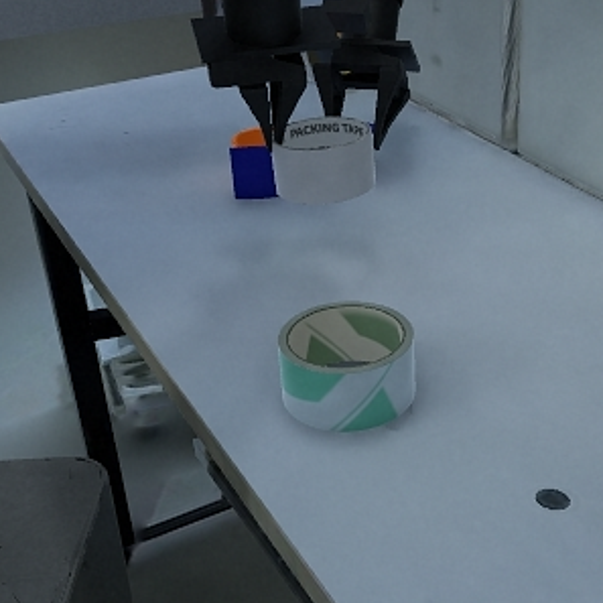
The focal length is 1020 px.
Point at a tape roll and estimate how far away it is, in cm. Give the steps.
Location: (315, 153)
Edge pixels: (274, 164), (373, 155)
Size in the image = √((373 − 274)² + (164 − 155)²) = 99 px
Actual size ≈ 8.0 cm
Depth = focal length × actual size / size in the image = 1020 × 8.0 / 99 = 82.4 cm
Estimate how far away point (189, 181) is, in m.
1.033
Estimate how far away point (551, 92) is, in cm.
101.2
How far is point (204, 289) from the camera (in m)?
0.834
